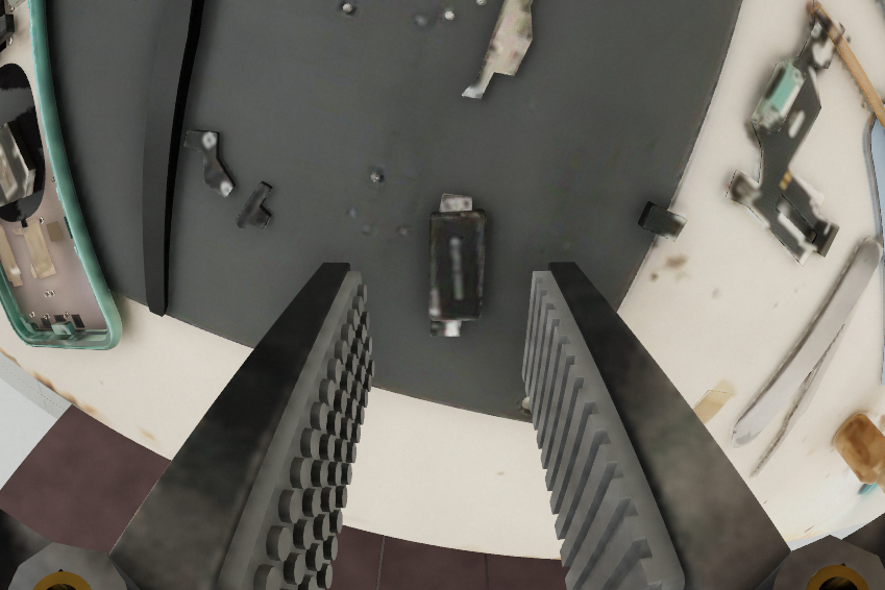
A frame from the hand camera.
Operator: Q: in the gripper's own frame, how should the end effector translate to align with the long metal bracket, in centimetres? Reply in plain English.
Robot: 1.4 cm right and 5.5 cm up to line up with the long metal bracket.
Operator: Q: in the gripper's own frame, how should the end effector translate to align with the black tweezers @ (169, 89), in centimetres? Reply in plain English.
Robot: 6.5 cm left and 4.4 cm up to line up with the black tweezers @ (169, 89).
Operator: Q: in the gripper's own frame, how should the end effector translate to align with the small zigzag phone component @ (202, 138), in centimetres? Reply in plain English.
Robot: 5.9 cm left and 3.1 cm up to line up with the small zigzag phone component @ (202, 138).
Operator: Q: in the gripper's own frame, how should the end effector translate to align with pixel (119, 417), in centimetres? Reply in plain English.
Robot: 14.0 cm left and 7.8 cm down to line up with pixel (119, 417).
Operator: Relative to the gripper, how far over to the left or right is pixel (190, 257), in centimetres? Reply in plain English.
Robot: 7.1 cm left, roughly.
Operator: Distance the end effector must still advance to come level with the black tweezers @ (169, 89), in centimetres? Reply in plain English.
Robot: Still 2.8 cm.
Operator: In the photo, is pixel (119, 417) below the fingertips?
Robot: Yes.
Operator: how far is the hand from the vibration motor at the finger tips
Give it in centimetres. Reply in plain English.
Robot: I estimate 3.0 cm.
